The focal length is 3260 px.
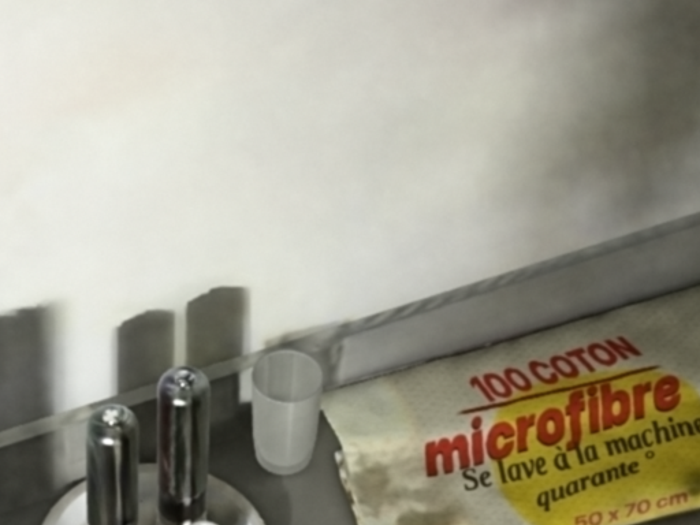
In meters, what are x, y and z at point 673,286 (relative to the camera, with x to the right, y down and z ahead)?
(0.344, 0.025, 3.483)

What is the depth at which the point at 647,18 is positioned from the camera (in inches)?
125.72

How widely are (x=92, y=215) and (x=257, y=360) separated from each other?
1.022 feet

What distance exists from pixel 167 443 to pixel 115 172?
0.924 ft

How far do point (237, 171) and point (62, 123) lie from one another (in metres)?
0.22

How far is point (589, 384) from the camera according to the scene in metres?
3.36

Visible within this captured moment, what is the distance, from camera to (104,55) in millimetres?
2896

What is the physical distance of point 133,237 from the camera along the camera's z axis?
10.096ft

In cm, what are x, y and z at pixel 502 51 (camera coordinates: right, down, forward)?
(14.6, -20.3, 313.1)

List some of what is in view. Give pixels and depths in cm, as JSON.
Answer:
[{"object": "translucent drinking cup", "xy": [283, 449], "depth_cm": 325.8}, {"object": "grinder", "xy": [177, 413], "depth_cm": 308.1}, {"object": "printed cream cloth", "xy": [570, 393], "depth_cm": 335.4}]

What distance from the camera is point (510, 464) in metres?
3.30

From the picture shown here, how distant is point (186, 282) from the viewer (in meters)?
3.16

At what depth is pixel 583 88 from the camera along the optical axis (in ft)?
10.57

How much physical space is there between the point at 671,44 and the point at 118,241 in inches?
23.45

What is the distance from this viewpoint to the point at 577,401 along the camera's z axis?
334.7 centimetres
